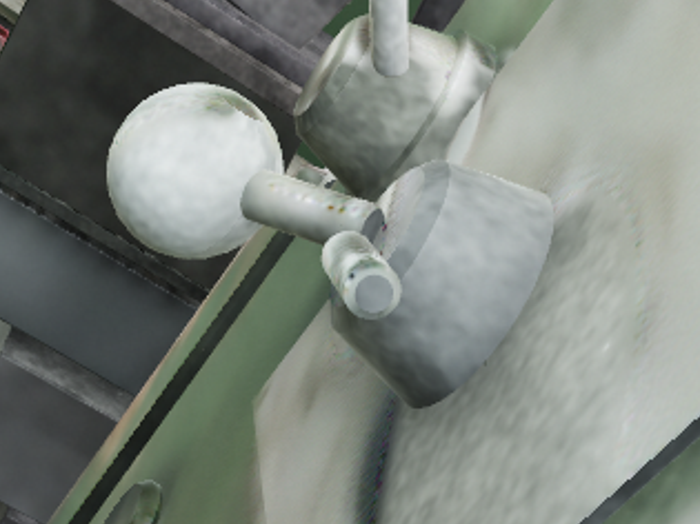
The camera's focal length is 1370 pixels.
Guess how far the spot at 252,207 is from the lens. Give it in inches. 11 inches
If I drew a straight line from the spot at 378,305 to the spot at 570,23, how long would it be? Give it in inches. 5 inches
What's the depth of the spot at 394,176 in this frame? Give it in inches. 14 inches
